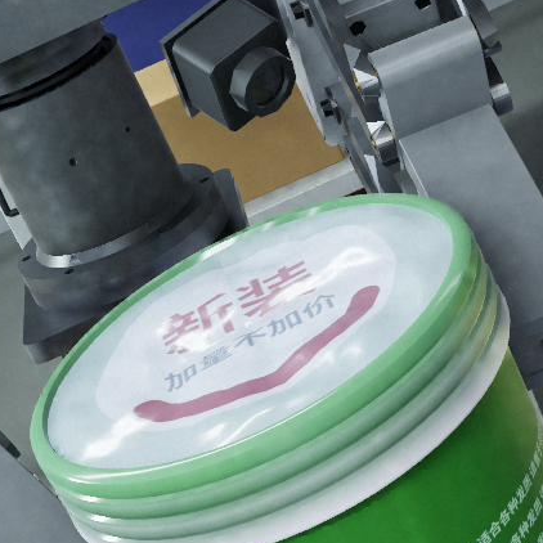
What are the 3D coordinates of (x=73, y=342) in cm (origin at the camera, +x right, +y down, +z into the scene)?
(-11.7, 4.2, 103.9)

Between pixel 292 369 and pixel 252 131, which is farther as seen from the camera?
pixel 252 131

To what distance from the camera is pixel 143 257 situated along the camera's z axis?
1033mm

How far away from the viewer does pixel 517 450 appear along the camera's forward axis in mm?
340

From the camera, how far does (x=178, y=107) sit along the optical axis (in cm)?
182.8

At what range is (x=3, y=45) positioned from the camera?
3.159 feet

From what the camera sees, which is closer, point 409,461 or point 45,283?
point 409,461

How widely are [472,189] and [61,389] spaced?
3.96 inches

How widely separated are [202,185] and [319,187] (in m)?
0.769

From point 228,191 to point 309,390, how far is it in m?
0.814

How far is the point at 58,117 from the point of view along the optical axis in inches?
39.83

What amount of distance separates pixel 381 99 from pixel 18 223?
4.690 ft

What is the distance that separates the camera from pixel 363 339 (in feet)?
1.057

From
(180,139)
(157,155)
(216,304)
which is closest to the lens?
(216,304)

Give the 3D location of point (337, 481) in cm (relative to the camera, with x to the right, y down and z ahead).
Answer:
(1.2, 3.8, 31.2)

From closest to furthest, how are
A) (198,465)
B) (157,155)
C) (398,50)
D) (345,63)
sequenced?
(198,465), (398,50), (345,63), (157,155)

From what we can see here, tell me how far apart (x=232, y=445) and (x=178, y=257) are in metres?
0.736

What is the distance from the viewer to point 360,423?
12.20 inches

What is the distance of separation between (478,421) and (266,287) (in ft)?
0.186

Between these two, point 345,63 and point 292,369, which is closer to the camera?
point 292,369

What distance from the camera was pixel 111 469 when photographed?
0.323 metres

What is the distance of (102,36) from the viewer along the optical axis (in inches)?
40.70

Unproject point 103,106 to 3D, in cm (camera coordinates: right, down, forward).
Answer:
(-9.8, -9.6, 102.2)
